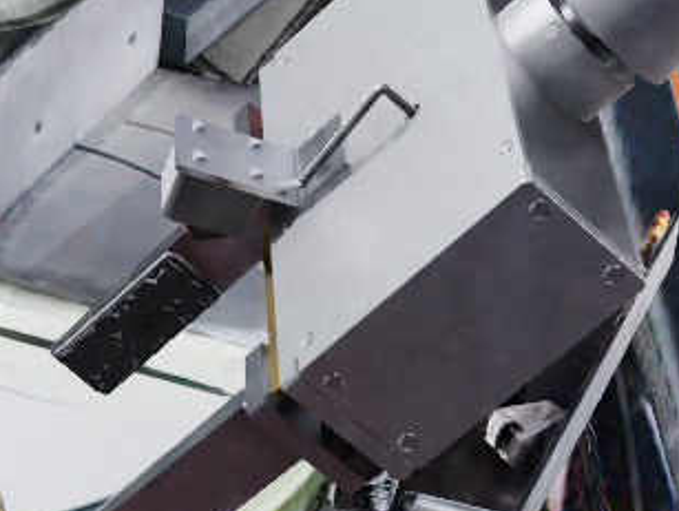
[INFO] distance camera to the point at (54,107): 101.3 centimeters.
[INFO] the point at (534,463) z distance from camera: 104.7 centimeters.
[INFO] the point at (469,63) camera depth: 62.1 centimeters.
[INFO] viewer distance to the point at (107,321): 73.2 centimeters.
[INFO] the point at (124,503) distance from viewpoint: 63.8 centimeters.
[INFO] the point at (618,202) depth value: 60.6 centimeters.
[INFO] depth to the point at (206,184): 63.8 centimeters.
